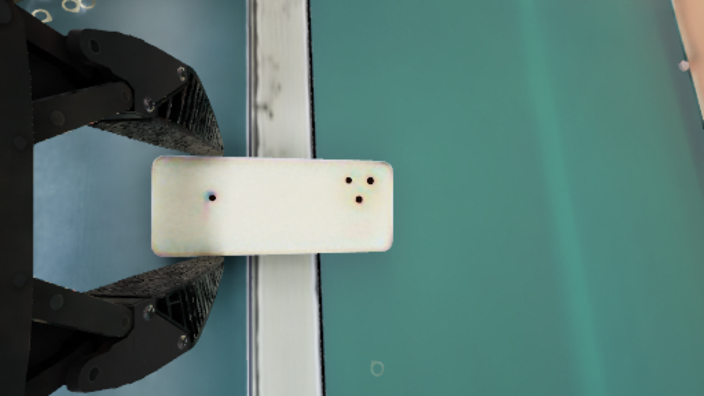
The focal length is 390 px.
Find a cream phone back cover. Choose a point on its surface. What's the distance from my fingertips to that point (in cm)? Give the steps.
Where the fingertips would meet: pixel (218, 206), depth ≈ 19.8 cm
Cream phone back cover: pixel (334, 204), depth ≈ 20.4 cm
Ahead = object depth − fingertip depth = 20.4 − 19.8 = 0.6 cm
Right of the fingertips ≈ 6.0 cm
Down from the fingertips ≈ -0.1 cm
Distance = √(ahead² + right² + down²) = √(0.6² + 6.0² + (-0.1)²) = 6.0 cm
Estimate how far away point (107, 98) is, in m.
0.106
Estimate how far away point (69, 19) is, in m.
0.218
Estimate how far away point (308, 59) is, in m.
0.259
